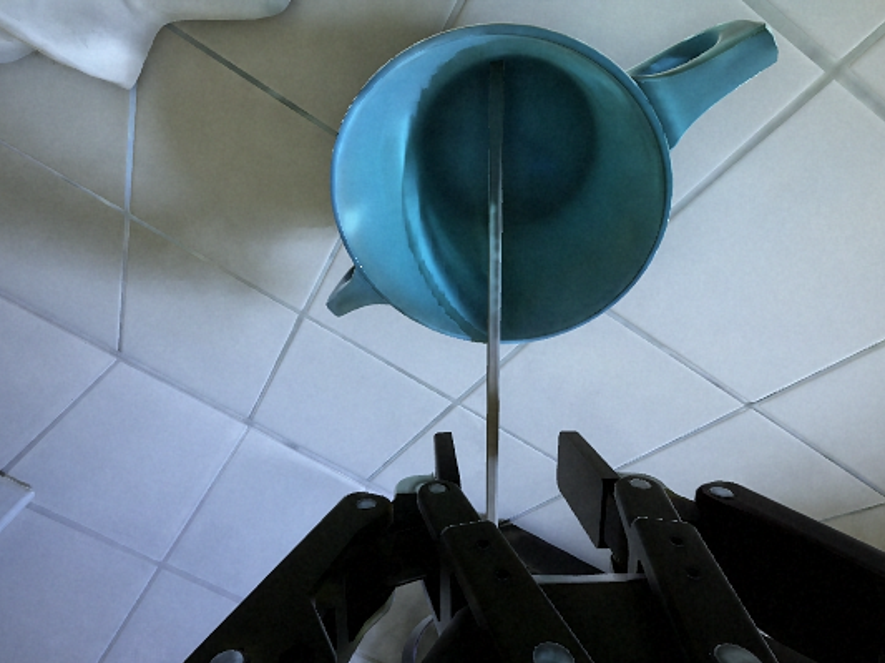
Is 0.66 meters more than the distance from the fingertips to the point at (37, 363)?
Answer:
Yep
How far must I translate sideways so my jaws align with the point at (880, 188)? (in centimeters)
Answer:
Right 13.2 centimeters
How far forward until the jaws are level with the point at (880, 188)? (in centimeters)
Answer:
~1.3 centimeters
